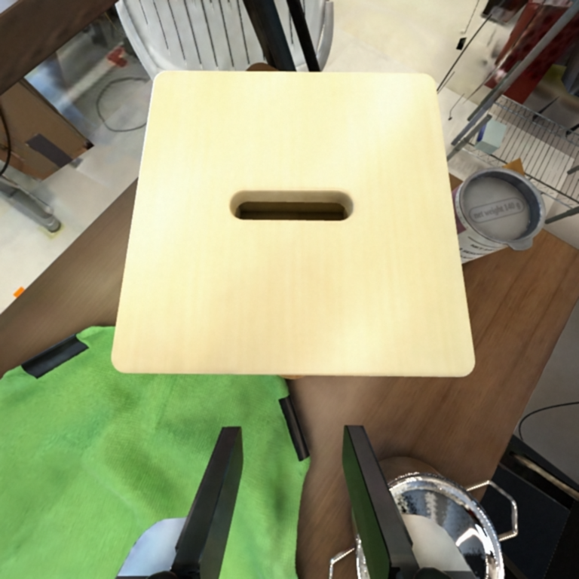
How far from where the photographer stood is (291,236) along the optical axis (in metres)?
0.086

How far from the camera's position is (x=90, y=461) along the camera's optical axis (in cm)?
15.8

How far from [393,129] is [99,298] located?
27.2cm

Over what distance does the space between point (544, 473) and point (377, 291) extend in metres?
0.249

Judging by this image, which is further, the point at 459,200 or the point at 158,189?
the point at 459,200

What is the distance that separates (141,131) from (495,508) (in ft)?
6.746

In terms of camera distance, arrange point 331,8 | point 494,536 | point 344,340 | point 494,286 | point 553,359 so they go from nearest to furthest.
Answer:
point 344,340 → point 494,536 → point 494,286 → point 331,8 → point 553,359

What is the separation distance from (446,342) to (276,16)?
375mm

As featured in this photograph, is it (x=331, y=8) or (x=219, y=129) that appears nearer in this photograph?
(x=219, y=129)

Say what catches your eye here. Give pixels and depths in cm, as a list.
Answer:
- wooden box (294, 283): 8.3 cm
- silver pot (392, 473): 14.9 cm

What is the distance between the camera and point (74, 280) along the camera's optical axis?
7.66 inches

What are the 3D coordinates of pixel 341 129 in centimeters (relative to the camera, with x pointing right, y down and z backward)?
(2.6, -7.9, -9.5)

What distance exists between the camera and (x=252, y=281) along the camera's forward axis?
0.083 meters

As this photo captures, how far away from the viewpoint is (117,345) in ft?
0.257

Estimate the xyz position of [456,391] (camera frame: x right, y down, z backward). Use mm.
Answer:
(153, 94, -178)

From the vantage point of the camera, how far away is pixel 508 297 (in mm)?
193

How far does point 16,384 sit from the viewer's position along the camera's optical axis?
0.171m

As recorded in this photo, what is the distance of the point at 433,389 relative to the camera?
0.584 feet
